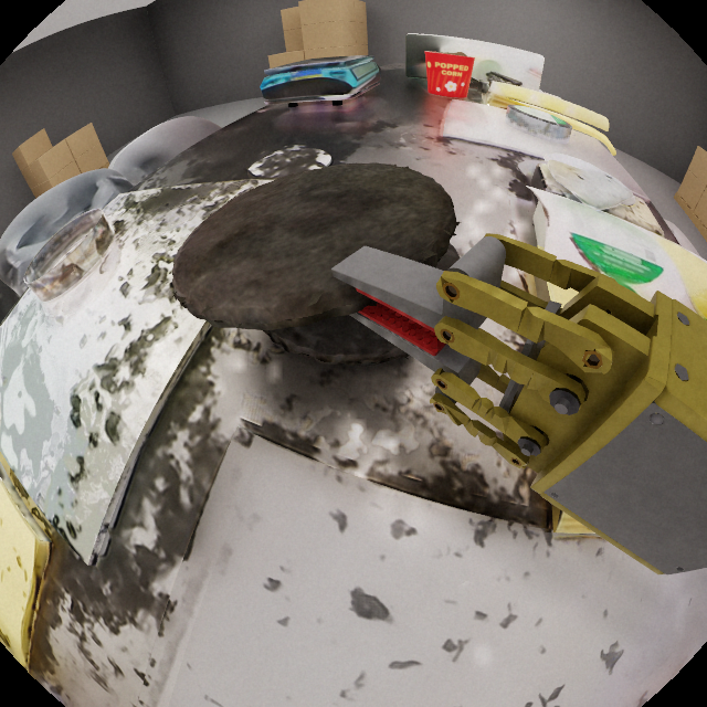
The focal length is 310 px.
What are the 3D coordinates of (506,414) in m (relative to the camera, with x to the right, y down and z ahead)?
(0.059, 0.023, 0.109)

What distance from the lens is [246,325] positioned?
5.87 inches

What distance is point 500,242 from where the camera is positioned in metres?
0.093

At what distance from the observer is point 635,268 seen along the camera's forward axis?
222 mm

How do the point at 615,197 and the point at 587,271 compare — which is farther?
the point at 615,197

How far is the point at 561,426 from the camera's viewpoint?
0.299 ft

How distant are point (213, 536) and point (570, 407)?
21.1 cm

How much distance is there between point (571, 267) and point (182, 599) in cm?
27.3

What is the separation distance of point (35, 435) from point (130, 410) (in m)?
0.152

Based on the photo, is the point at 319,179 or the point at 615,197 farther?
the point at 615,197

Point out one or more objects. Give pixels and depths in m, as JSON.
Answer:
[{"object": "dark round disc", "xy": [408, 214], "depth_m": 0.171}, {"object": "red popcorn bucket", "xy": [458, 71], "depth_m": 0.730}, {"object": "blue black box", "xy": [318, 76], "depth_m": 0.607}, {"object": "white board", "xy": [177, 642], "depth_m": 0.123}]

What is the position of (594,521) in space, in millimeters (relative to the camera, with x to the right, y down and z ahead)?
(102, 71, 91)

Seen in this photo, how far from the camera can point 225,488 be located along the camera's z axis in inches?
7.44

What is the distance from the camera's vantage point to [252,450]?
0.204 m

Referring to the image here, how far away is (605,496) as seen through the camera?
0.259 feet

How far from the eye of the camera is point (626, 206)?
0.304m

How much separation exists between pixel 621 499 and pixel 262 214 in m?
0.260

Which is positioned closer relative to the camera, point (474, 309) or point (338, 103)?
point (474, 309)
